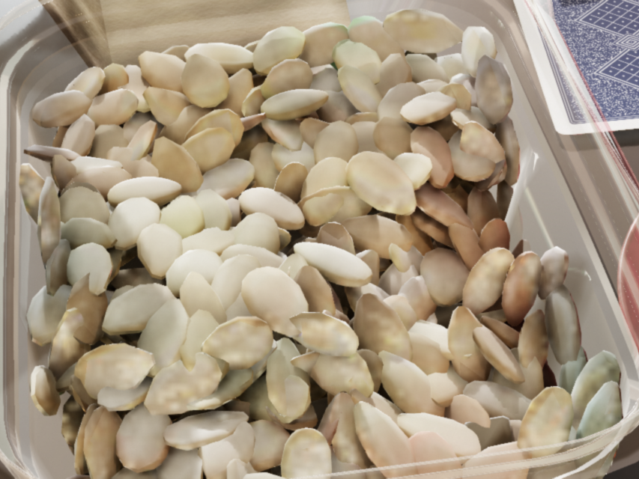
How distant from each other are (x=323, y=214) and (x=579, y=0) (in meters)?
0.173

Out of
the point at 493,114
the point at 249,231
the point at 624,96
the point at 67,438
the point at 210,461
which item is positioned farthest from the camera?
the point at 624,96

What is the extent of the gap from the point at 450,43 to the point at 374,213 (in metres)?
0.058

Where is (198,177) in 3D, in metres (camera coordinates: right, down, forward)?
(-0.029, -0.015, 0.397)

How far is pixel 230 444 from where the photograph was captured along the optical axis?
33.1 centimetres

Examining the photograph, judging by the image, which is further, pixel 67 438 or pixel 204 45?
pixel 204 45

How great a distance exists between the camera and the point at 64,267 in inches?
14.30

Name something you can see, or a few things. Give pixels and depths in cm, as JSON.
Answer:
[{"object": "seed", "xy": [306, 99], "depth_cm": 41.5}]

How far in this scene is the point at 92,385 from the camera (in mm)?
342

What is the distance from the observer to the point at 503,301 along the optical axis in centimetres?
37.5

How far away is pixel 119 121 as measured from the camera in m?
0.417

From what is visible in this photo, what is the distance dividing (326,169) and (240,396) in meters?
0.069

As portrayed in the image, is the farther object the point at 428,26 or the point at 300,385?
the point at 428,26

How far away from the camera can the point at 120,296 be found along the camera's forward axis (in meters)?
0.354

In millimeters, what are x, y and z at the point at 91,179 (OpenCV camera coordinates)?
(-55, -14, 393)

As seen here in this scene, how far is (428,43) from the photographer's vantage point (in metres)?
0.431

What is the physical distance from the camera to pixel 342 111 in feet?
1.382

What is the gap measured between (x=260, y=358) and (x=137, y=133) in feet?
0.280
